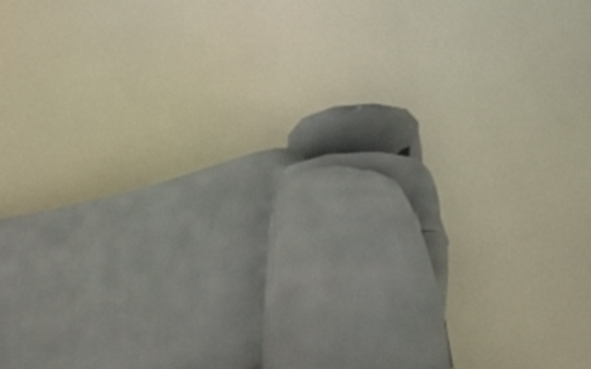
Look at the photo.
What's the distance from my viewpoint to the spot at pixel <463, 158> (centimetres)? -> About 15.6 centimetres from the camera.
How do the spot at pixel <299, 189> and the spot at pixel <151, 23> compare, which is closer to the camera? -> Should be the spot at pixel <299, 189>.
Which has the larger distance to the camera, the spot at pixel <329, 187> or the spot at pixel <181, 107>? -> The spot at pixel <181, 107> lies farther out.
How much distance separates the camera from the spot at pixel <323, 107> (centimetres)? -> It's 16.0 centimetres away.
